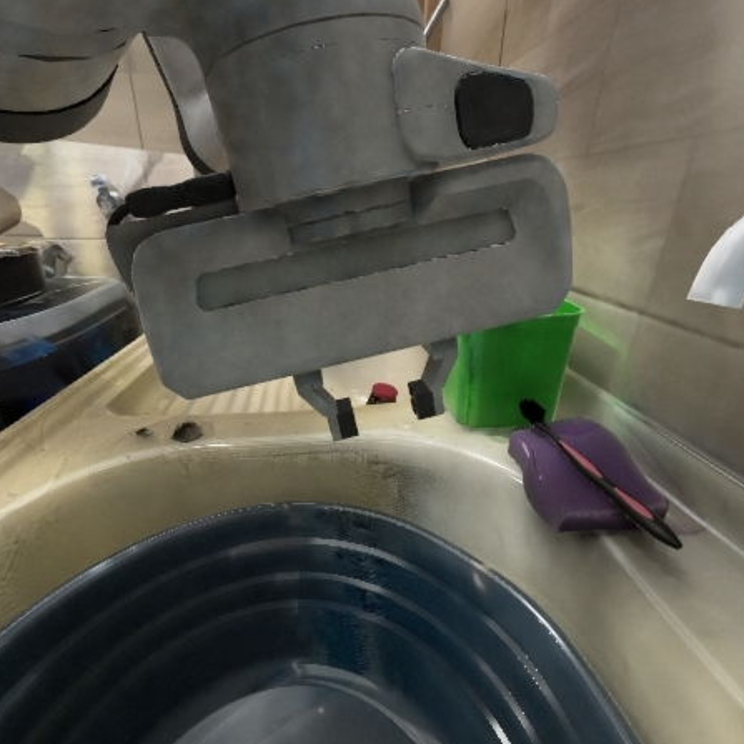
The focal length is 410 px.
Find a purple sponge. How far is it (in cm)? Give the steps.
Pixel: (560, 486)
Edges: (539, 517), (582, 474)
Apparent size = sqrt((582 - 539)**2 + (517 - 474)**2) = 61 px
Actual size ~ 4.7 cm
Depth = focal length * actual size / apparent size = 410 * 4.7 / 61 = 31.6 cm
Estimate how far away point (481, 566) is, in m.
0.33
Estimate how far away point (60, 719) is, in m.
0.26
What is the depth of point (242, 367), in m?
0.19
